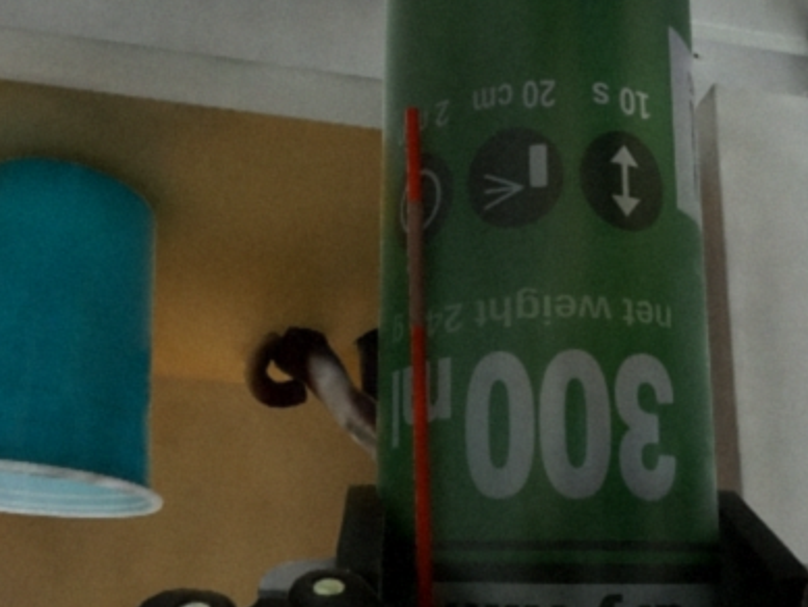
<question>What's the z-distance of the blue cup @ (71,348) from the camera?</question>
<answer>Somewhere near 0.269m.</answer>
<question>On which side, left or right, of the fingers is the blue cup @ (71,348)?</question>
<answer>Looks like left.</answer>
